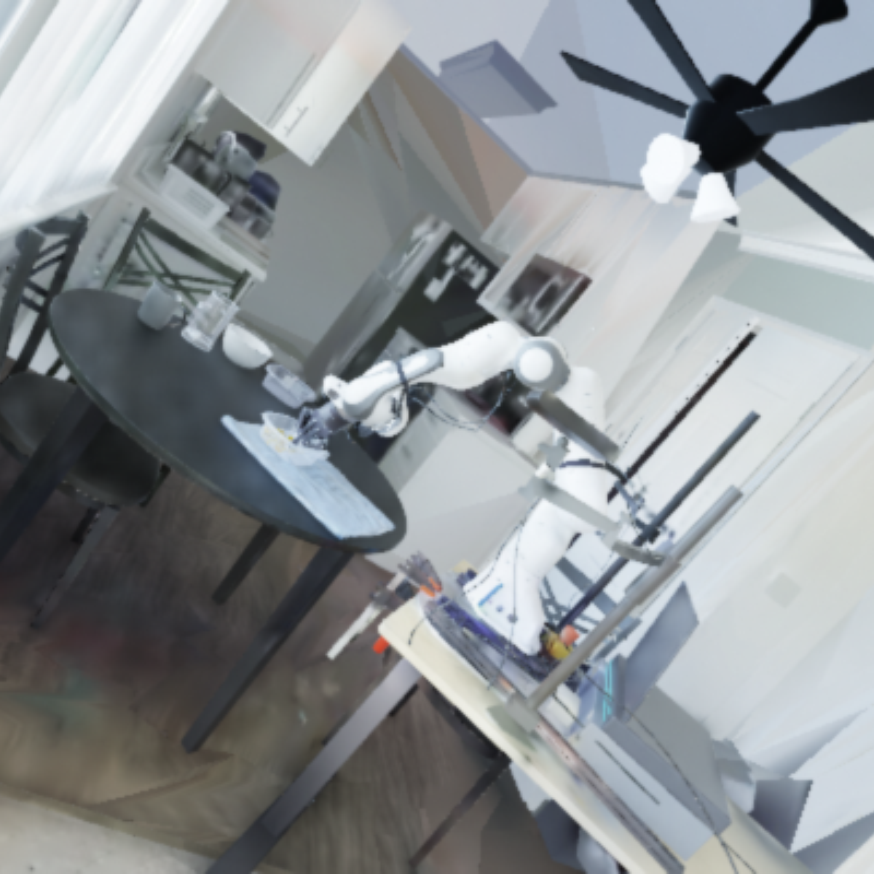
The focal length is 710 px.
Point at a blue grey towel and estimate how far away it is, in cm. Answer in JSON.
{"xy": [344, 503], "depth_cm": 180.4}
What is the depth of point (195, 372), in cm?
190.1
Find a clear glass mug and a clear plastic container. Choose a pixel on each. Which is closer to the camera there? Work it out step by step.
Clear glass mug: pixel (213, 315), depth ≈ 207.8 cm
Clear plastic container: pixel (306, 457), depth ≈ 178.9 cm
Comparison: 178.9 < 207.8
Answer: clear plastic container
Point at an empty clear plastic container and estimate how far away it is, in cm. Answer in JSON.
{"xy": [276, 383], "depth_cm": 219.3}
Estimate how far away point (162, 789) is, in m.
1.69
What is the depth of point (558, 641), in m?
1.77
